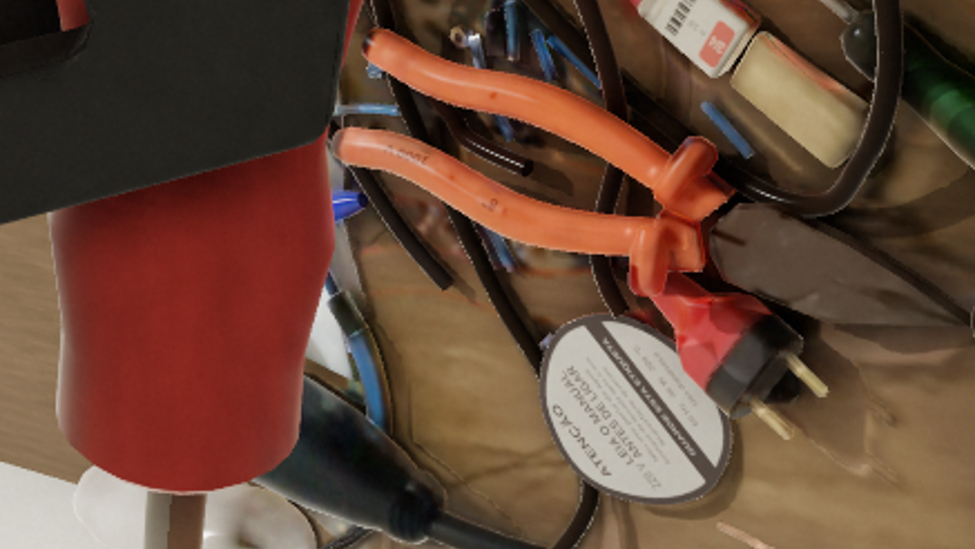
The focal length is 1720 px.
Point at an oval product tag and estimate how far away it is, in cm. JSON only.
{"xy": [643, 454], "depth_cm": 60.3}
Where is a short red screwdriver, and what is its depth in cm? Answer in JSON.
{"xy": [137, 384], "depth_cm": 12.1}
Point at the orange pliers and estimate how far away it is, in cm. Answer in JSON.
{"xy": [458, 184], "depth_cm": 56.6}
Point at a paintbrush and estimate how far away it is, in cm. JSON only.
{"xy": [710, 27], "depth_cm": 50.1}
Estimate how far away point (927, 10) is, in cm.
46.0
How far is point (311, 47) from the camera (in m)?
0.102
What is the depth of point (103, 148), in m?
0.104
